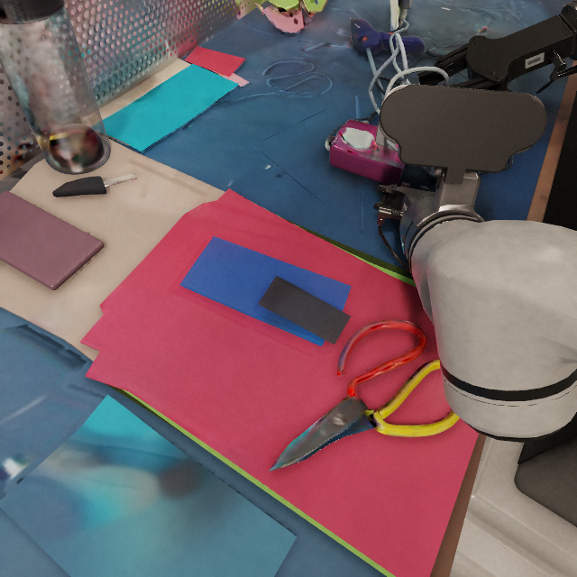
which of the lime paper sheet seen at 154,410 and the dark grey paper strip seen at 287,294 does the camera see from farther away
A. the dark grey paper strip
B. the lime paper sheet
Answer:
A
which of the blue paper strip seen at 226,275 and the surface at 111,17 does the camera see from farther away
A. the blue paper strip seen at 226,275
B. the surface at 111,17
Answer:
B
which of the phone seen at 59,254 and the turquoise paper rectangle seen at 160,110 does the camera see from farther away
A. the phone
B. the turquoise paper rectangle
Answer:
B
